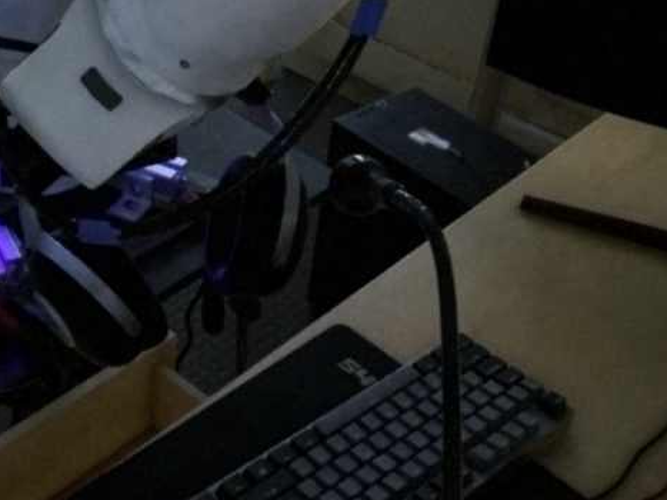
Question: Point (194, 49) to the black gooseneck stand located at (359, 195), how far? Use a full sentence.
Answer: From point (194, 49) to the black gooseneck stand located at (359, 195) it is 113 mm.

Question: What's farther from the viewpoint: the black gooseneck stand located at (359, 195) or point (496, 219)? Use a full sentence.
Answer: Measured from the camera, the farther of the black gooseneck stand located at (359, 195) and point (496, 219) is point (496, 219).

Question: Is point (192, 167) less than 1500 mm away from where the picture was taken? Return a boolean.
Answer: true

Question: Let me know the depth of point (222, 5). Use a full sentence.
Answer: Along the camera's viewing axis, point (222, 5) is 403 mm out.

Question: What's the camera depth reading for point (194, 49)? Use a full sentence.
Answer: The photo places point (194, 49) at a depth of 436 mm.

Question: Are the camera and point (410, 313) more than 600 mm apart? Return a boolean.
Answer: true

